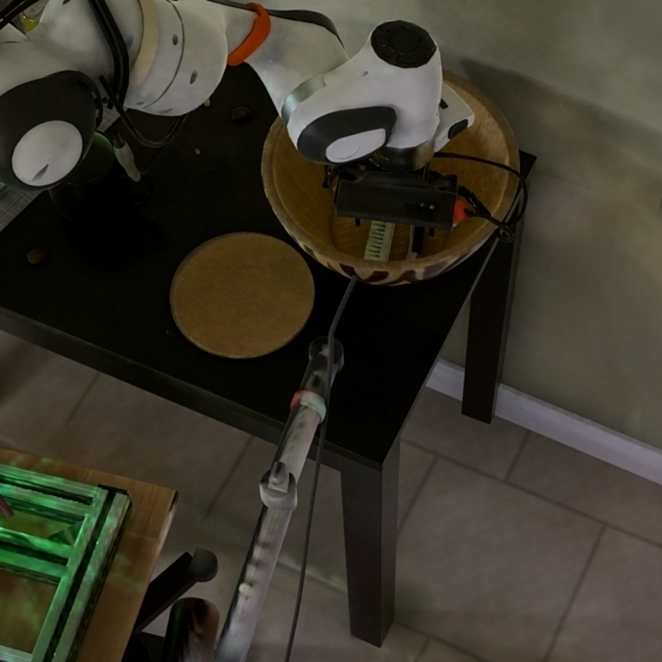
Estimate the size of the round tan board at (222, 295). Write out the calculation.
Physical span: about 18.3 cm
Edge pixels: (169, 295), (314, 295)
Apparent span = 314 - 169 = 145 px
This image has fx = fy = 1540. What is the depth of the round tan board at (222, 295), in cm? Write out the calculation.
Distance from the camera = focal length * physical span / apparent span = 1540 * 18.3 / 145 = 194.4 cm
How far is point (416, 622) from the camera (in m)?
2.501
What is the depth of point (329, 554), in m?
2.565
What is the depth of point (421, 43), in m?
1.625
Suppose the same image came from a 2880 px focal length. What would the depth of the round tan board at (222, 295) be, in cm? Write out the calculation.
Distance from the camera = focal length * physical span / apparent span = 2880 * 18.3 / 145 = 363.5 cm
